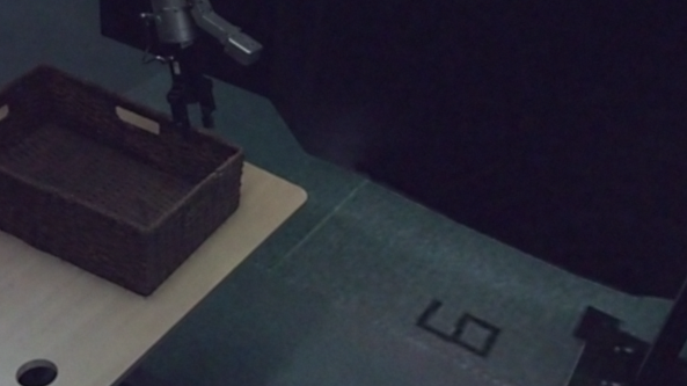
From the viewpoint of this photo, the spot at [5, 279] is 1.24m away.
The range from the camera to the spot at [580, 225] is 2.24m.
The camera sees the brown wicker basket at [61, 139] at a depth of 1.50m.
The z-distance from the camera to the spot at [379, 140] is 2.45m.
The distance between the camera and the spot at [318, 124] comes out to 2.54m.
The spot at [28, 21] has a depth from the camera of 3.01m.
